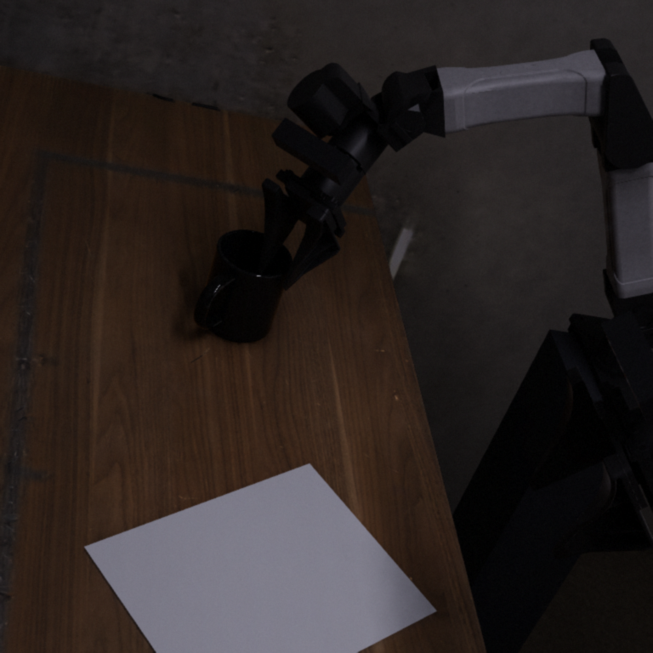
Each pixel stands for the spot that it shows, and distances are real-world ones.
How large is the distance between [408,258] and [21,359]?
3.099 ft

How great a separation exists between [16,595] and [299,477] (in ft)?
1.099

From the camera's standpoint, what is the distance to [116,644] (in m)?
1.032

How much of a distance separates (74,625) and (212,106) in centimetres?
99.9

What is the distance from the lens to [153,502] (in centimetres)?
117.1

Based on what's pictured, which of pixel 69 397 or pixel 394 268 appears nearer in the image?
pixel 69 397

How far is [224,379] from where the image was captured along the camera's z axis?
134.5 cm

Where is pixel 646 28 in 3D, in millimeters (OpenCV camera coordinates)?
(502, -468, 1837)

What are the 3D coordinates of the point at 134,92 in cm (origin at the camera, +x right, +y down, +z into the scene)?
(-29.4, -36.0, 179.7)

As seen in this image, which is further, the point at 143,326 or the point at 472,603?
the point at 143,326

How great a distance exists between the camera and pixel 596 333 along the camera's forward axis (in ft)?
5.333

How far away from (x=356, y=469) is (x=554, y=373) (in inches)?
16.46

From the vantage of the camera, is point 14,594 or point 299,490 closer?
point 14,594

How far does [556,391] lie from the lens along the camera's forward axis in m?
1.579

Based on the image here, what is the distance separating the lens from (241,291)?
135.0 centimetres

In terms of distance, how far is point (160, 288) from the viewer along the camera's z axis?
144.0 cm

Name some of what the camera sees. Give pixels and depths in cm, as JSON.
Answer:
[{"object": "white paper", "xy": [195, 593], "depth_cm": 109.6}]

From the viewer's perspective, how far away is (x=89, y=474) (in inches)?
46.24
